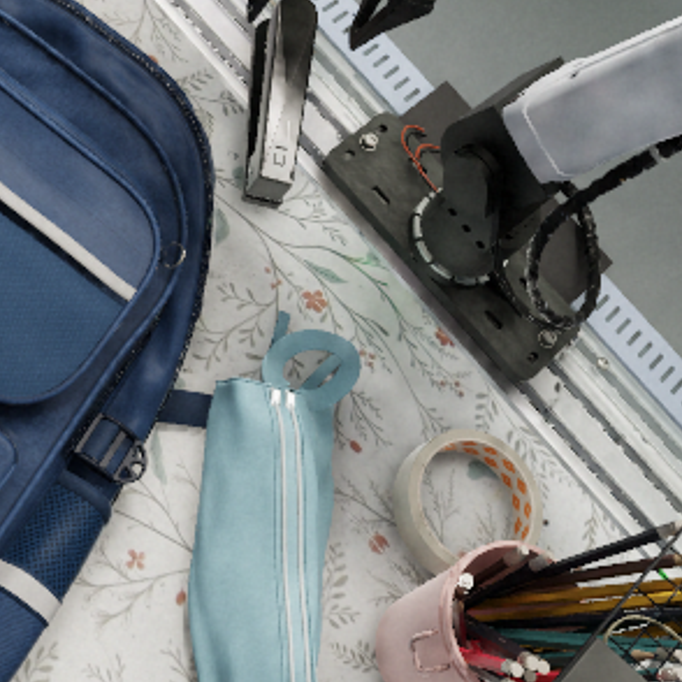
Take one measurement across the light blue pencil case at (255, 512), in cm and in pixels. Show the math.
Actual size ≈ 7.9 cm
Opposite edges: (197, 506), (331, 521)
Size in pixels = √((331 - 197)² + (521 - 506)²) = 135 px
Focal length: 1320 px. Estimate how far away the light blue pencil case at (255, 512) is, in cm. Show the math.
Depth = focal length × actual size / size in pixels = 1320 × 7.9 / 135 = 77.2 cm
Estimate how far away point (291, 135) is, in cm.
84.9
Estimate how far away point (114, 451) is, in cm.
73.1
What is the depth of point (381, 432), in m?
0.823
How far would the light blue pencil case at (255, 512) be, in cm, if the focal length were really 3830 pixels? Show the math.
Depth = focal length × actual size / size in pixels = 3830 × 7.9 / 135 = 224.1 cm
